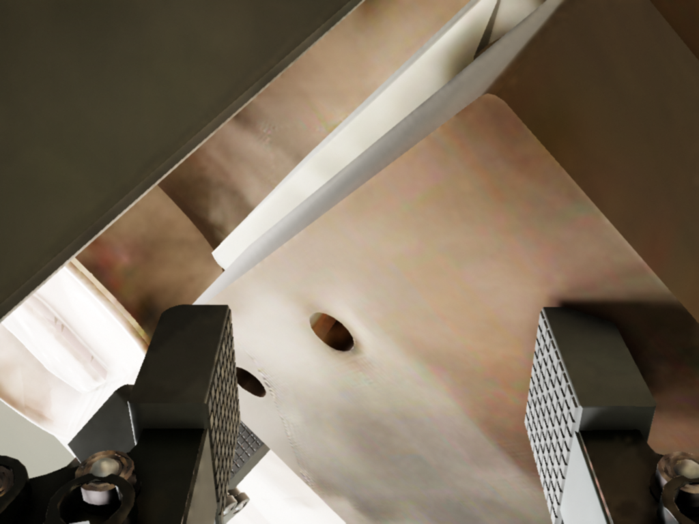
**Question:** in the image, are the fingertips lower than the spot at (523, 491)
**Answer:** No.

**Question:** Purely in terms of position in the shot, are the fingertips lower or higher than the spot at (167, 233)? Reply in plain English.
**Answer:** In the shot, the fingertips appear lower than the spot at (167, 233).

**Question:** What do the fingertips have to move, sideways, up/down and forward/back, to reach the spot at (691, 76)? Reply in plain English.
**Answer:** 3.7 cm to the right, 3.2 cm up and 2.0 cm forward, gripper frame.

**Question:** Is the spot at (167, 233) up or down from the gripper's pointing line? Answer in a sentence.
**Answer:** To aim directly at the spot at (167, 233), the end effector must shift, in its own frame, down.

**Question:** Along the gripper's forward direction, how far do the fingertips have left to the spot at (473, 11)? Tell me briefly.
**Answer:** Around 4.0 cm forward.

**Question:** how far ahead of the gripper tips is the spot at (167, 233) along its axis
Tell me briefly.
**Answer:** Estimated 15.9 cm.

